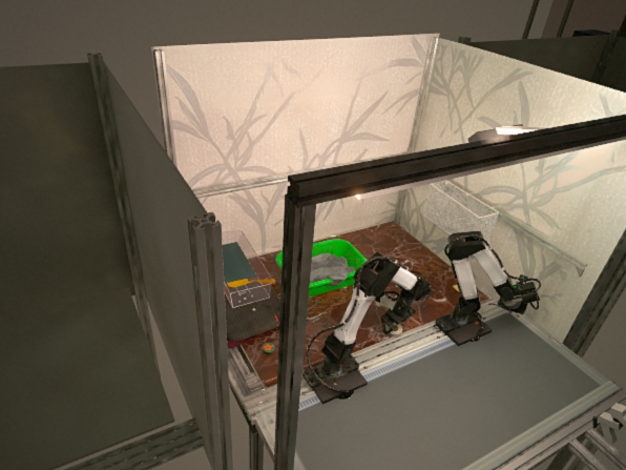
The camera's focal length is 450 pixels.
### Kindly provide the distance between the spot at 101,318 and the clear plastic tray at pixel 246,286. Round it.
0.7 m.

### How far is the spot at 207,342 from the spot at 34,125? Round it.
1.1 m.

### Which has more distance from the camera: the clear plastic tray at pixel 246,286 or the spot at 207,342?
The clear plastic tray at pixel 246,286.

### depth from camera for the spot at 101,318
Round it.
1.7 m.

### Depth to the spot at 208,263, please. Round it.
0.7 m.

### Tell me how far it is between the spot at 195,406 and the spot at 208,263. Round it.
0.8 m.

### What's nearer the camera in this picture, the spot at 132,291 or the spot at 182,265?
The spot at 182,265.

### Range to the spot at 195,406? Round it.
1.4 m.

